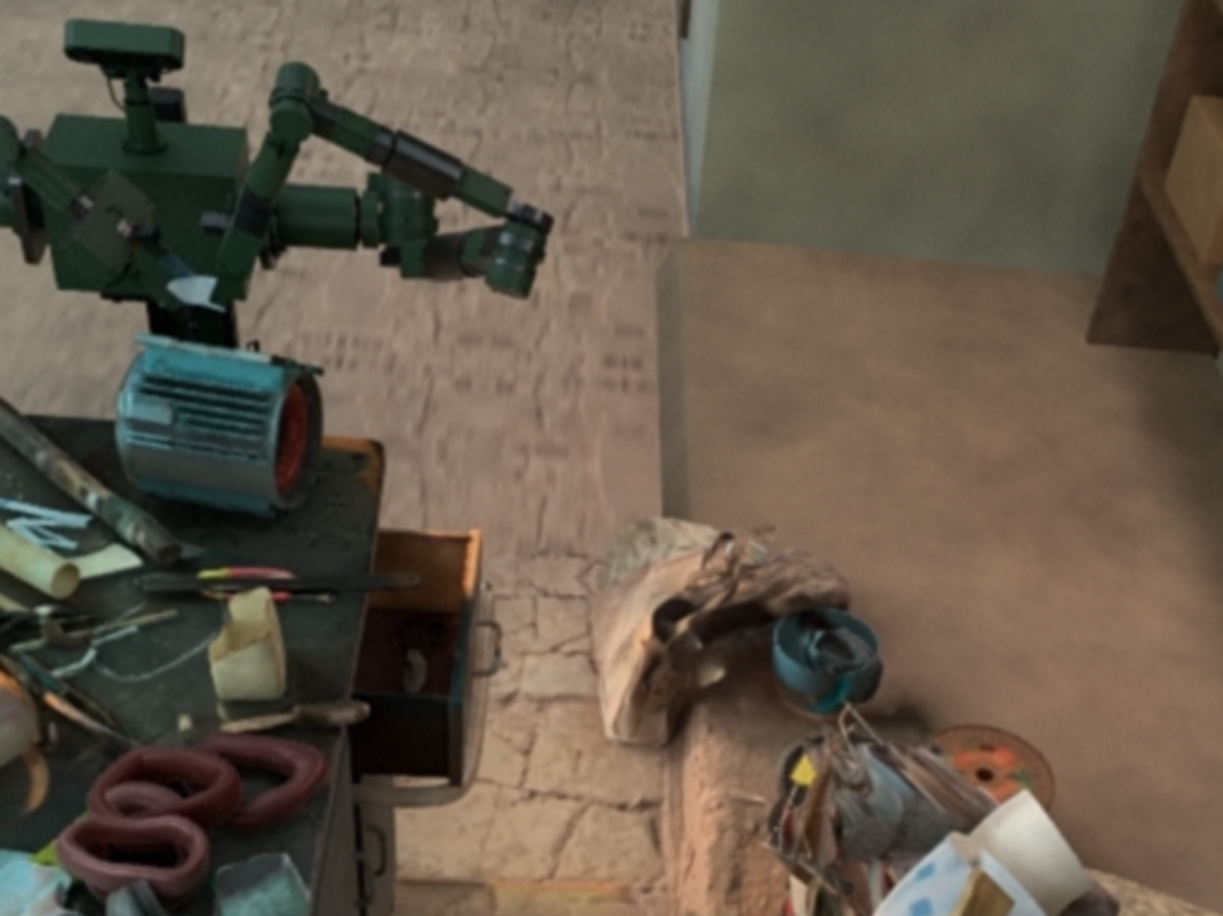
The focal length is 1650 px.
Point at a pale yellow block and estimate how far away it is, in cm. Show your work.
Position in the image: (231, 653)
Edge pixels: (246, 589), (246, 699)
Apparent size = 699 - 589 = 110 px
Actual size ≈ 12.7 cm
Distance from the camera = focal length * actual size / apparent size = 1650 * 12.7 / 110 = 190.5 cm
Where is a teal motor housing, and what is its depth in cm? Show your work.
Position in the image: (241, 416)
Edge pixels: (118, 410), (321, 443)
Apparent size = sqrt((321 - 118)^2 + (443 - 410)^2) = 206 px
Actual size ≈ 26.7 cm
Distance from the camera = focal length * actual size / apparent size = 1650 * 26.7 / 206 = 213.9 cm
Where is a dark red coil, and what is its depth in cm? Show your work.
Position in the image: (70, 842)
Edge pixels: (55, 856), (208, 856)
Apparent size = 208 - 55 = 153 px
Actual size ≈ 14.5 cm
Distance from the camera = focal length * actual size / apparent size = 1650 * 14.5 / 153 = 156.4 cm
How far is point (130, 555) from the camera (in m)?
2.063
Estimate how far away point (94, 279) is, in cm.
218.0
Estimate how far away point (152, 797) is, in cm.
172.5
